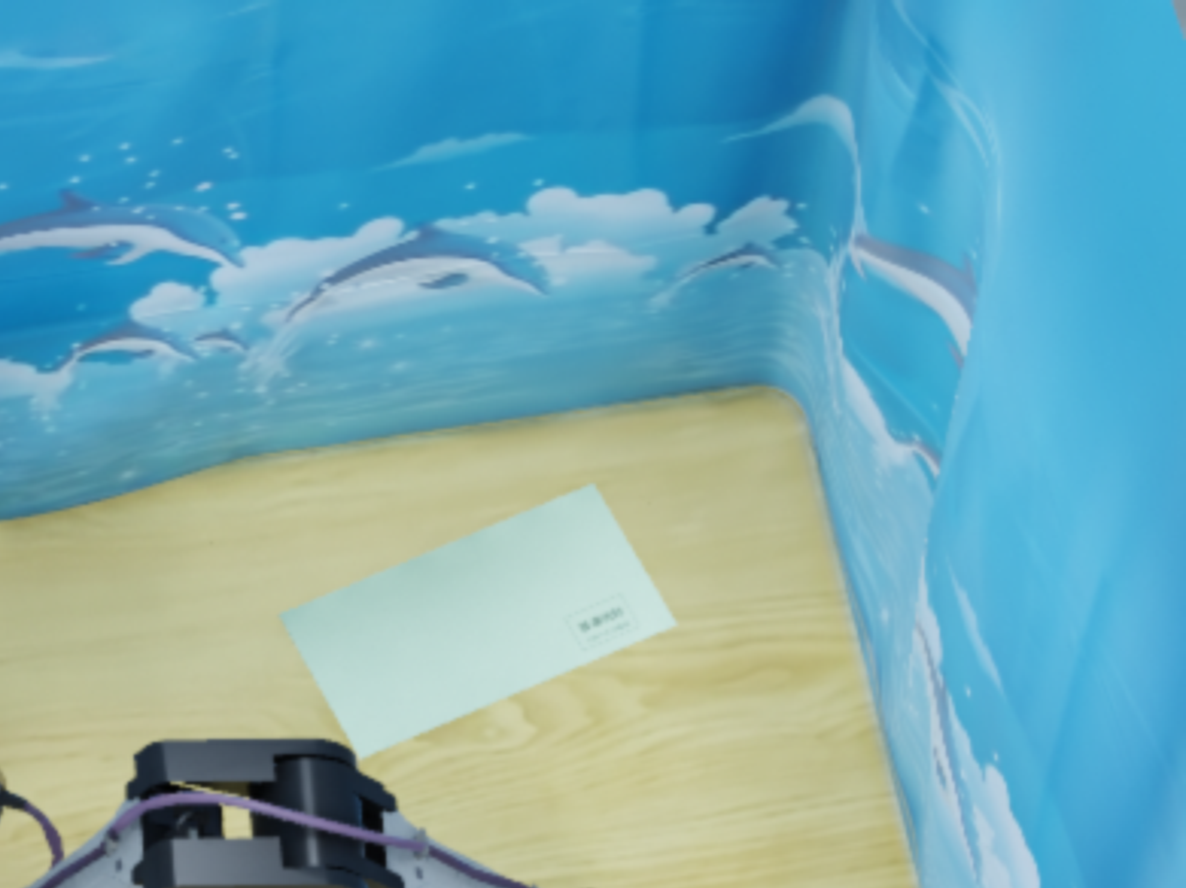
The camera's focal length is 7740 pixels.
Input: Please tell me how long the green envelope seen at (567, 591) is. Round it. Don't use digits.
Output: Twenty-two centimetres
